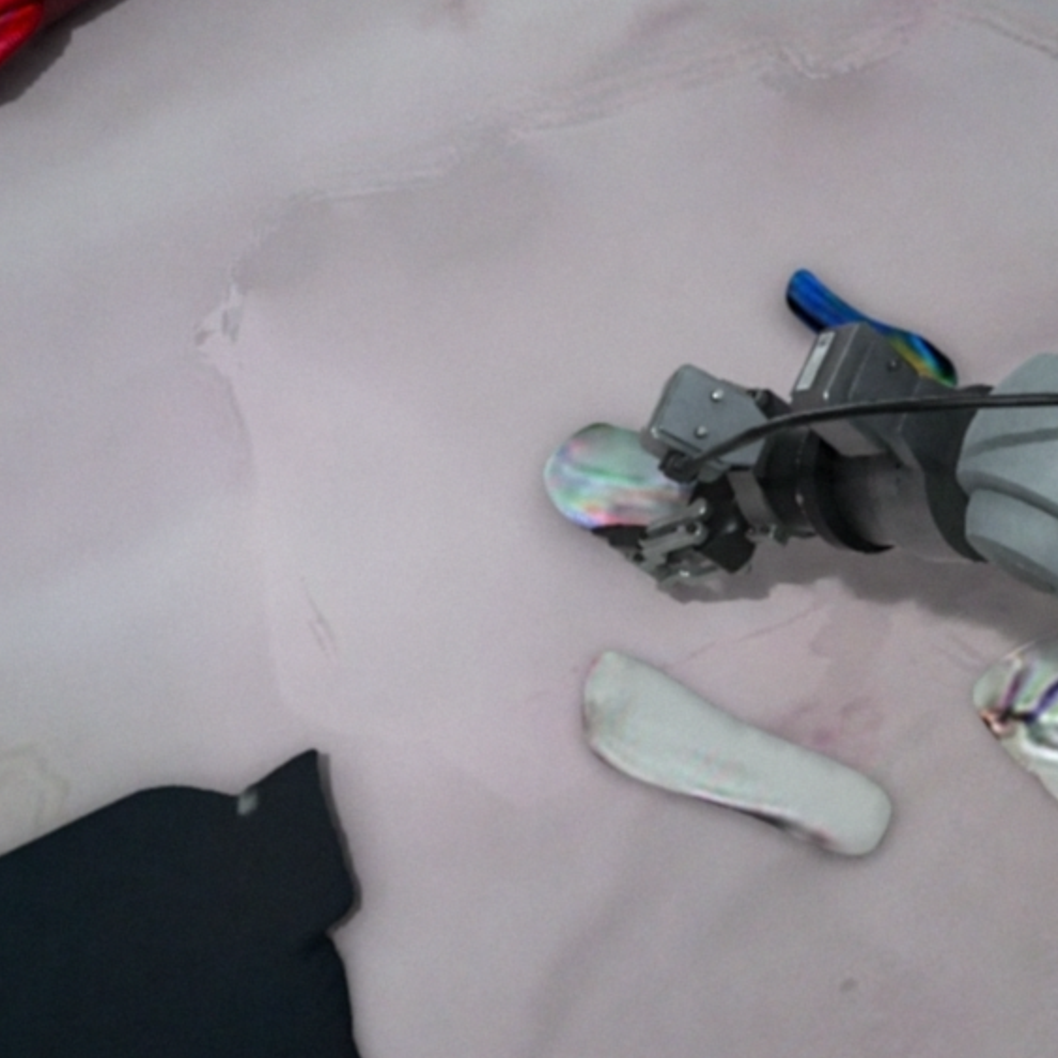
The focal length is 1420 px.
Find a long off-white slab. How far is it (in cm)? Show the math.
Location: (713, 754)
Opposite edges: (584, 692), (881, 841)
Size in the image = √((881 - 584)² + (841 - 692)²) = 332 px
Actual size ≈ 16.8 cm
Distance from the camera = focal length · actual size / size in the image = 1420 · 16.8 / 332 = 71.9 cm
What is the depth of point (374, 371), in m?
0.863
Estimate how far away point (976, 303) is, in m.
0.854
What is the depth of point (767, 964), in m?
0.685
